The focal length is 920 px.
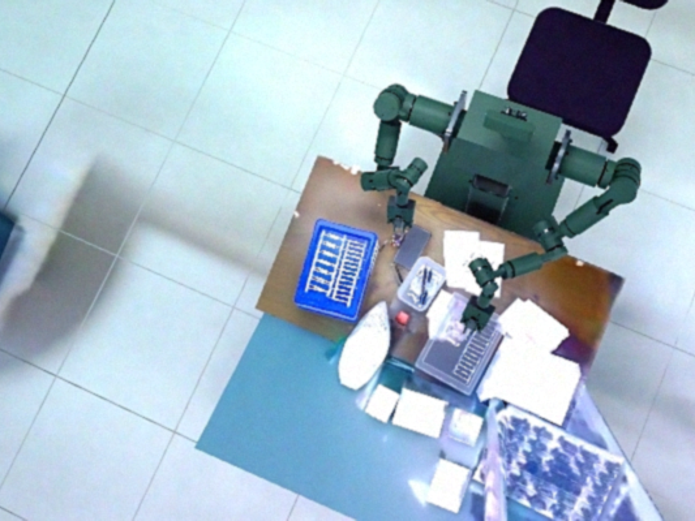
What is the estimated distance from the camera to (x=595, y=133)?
152.46 inches

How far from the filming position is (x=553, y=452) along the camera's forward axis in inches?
128.79

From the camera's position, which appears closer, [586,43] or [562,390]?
[562,390]

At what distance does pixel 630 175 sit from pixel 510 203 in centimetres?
102.8

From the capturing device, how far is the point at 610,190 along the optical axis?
9.762 ft

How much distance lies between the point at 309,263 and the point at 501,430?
2.961 feet

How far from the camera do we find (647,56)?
3906 mm

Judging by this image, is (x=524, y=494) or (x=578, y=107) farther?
(x=578, y=107)

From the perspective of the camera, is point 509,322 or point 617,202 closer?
point 617,202

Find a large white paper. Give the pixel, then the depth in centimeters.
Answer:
(509, 382), 334.1 centimeters

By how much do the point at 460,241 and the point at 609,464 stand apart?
0.95 meters

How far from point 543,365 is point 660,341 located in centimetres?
103.1

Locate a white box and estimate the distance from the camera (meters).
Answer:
(446, 473), 3.233 meters

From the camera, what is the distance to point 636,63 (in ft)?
12.79

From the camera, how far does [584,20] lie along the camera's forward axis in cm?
395.8

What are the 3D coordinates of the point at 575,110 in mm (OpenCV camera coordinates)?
(952, -629, 3869)

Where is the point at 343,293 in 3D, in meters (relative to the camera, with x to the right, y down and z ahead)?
(-0.014, 0.119, 3.291)

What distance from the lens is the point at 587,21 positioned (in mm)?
3956

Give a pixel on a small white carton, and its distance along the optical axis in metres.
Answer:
(384, 397), 3.288 metres

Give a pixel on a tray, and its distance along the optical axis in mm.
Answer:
(576,473), 3255 mm

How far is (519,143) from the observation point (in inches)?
116.44
